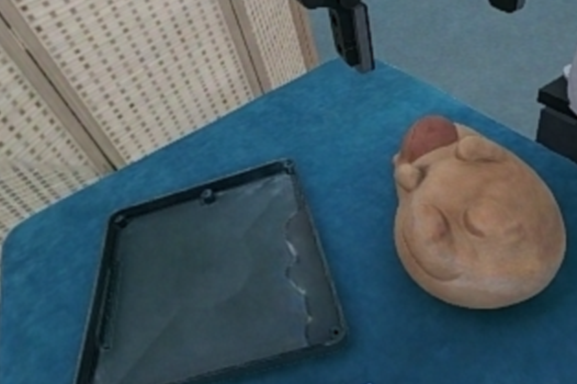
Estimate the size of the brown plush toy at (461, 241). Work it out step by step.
Physical size ≈ 14.6 cm
Opposite edges: (435, 295), (507, 150)
Apparent size = √((507 - 435)² + (295 - 150)²) = 162 px
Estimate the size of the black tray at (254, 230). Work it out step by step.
Physical size ≈ 28.8 cm
Opposite edges: (88, 312), (323, 251)
Apparent size = √((323 - 88)² + (312 - 251)²) = 243 px
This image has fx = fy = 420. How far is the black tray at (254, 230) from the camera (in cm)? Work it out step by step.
Distance from the camera = focal length · physical size / apparent size = 420 · 28.8 / 243 = 49.8 cm
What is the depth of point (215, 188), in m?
0.613
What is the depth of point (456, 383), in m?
0.364
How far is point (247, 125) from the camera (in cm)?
72.5
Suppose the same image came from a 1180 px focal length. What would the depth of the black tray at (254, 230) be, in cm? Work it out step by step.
Distance from the camera = focal length · physical size / apparent size = 1180 · 28.8 / 243 = 139.9 cm
